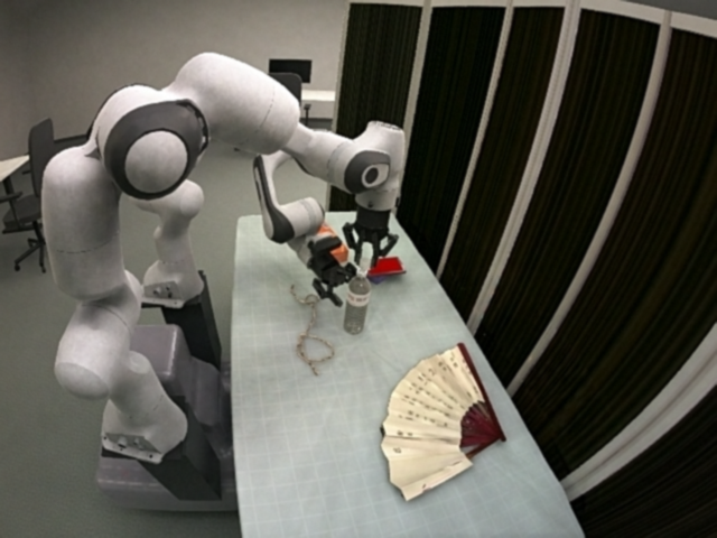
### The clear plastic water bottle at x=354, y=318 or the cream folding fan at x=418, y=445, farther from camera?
The clear plastic water bottle

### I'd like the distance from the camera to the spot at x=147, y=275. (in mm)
949 millimetres

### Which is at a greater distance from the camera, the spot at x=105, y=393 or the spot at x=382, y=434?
The spot at x=382, y=434

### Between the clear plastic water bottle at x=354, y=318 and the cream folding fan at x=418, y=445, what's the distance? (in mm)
375 millimetres

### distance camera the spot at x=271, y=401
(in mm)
768 millimetres

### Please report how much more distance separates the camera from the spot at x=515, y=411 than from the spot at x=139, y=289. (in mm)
273 millimetres

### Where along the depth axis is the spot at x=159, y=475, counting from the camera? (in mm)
675 millimetres

